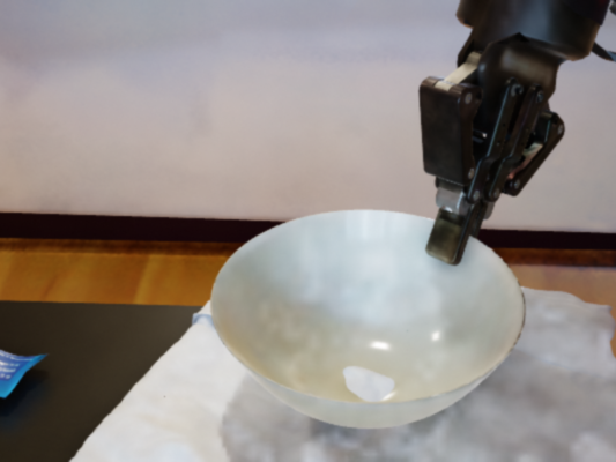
<question>Estimate depth: the bowl at [338, 270]. Round it.</question>
<answer>0.99 metres</answer>
<question>Has the surface at [431, 425] got more than 0.4 metres of space between it and the camera?</question>
<answer>yes</answer>
<question>In this picture, how far from the camera is the surface at [154, 320]? Round it.</question>
<answer>1.08 metres</answer>
